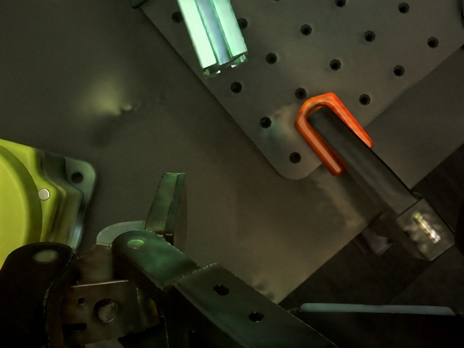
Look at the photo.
Q: Is the gripper currently to the right of pixel 37,18, so that it must move left? Yes or no?
A: yes
Q: Given the gripper's current pointing direction, how far ahead of the fingertips is pixel 266,148? Measure in m.
A: Something like 0.111 metres.
Q: In this picture, how far from the camera is pixel 371,32? Measure in m.
A: Its depth is about 0.293 metres.
Q: Shift needed to aim at pixel 371,32, excluding any forward motion? Measure in m.
A: Roughly 0.050 metres right and 0.026 metres up.
Q: What's the range from the camera to pixel 37,18? Measure in m.
A: Roughly 0.299 metres from the viewpoint.
Q: Which direction and how far sideways to align the fingertips with pixel 266,148? Measure in m.
A: 0.009 metres left, roughly.
Q: Up-down offset from the TCP line to pixel 37,18, per the wrist camera? Measure in m.
A: 0.032 metres up in the wrist view.
